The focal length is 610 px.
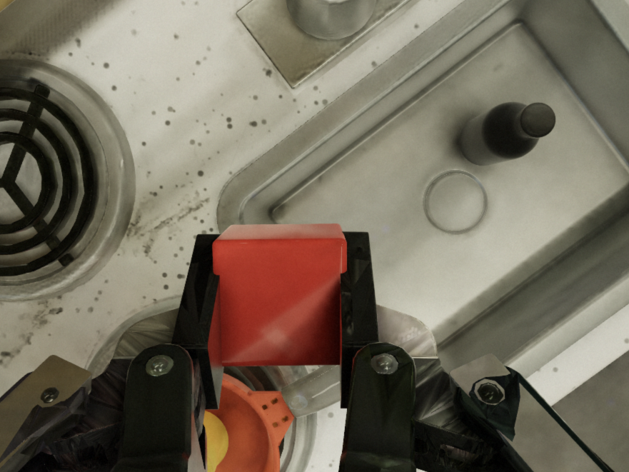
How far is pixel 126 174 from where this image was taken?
13.15 inches

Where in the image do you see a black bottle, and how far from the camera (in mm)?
(505,128), 320 mm

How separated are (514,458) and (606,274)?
0.28 m

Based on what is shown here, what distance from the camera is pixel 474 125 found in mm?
362

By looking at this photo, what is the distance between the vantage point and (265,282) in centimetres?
13.7

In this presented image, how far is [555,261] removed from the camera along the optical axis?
404mm

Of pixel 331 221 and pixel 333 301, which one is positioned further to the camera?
pixel 331 221

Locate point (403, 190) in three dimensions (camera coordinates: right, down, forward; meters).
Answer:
(0.059, -0.030, 0.405)

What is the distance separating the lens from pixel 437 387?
0.384ft

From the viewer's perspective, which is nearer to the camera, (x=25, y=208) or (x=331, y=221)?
(x=25, y=208)

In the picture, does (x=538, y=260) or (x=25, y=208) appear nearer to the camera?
(x=25, y=208)

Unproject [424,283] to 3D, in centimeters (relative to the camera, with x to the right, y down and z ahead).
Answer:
(7.3, 3.1, 40.8)

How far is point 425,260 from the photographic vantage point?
0.41 meters

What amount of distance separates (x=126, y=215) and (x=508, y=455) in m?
0.28

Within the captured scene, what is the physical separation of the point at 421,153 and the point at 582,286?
129mm

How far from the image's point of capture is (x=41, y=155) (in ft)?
1.07

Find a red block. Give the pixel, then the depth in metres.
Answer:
(274, 326), 0.139 metres

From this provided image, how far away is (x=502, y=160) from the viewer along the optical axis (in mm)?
349

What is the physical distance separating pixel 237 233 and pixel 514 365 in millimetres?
242
